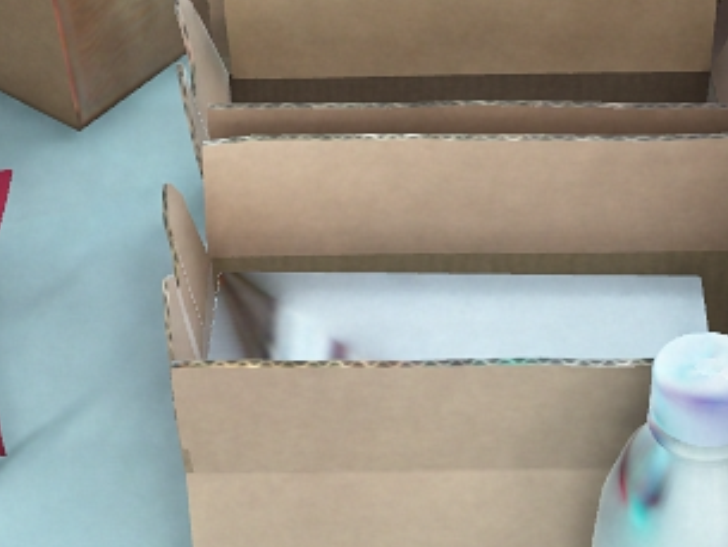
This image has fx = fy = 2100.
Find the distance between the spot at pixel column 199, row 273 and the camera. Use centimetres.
77.9 centimeters
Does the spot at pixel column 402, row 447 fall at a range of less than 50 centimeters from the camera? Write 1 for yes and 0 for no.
0
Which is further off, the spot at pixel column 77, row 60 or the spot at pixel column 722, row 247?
the spot at pixel column 77, row 60
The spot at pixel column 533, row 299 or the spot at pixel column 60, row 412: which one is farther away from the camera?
the spot at pixel column 60, row 412
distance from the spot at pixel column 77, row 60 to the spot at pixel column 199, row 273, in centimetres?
32.0 centimeters
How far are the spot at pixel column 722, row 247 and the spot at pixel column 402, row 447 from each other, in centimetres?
16.3 centimeters
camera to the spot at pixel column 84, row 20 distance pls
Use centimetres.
106.0 centimeters
